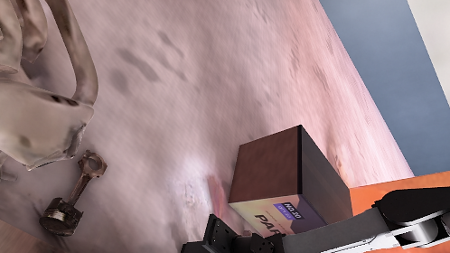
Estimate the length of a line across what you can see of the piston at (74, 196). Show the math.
True size ≈ 19.7 cm
Endpoints: (52, 232), (101, 156)
Apparent size = sqrt((101 - 52)^2 + (232 - 156)^2) = 90 px
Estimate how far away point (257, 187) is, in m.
0.967
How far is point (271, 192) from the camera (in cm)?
91.2
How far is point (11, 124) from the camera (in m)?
0.423
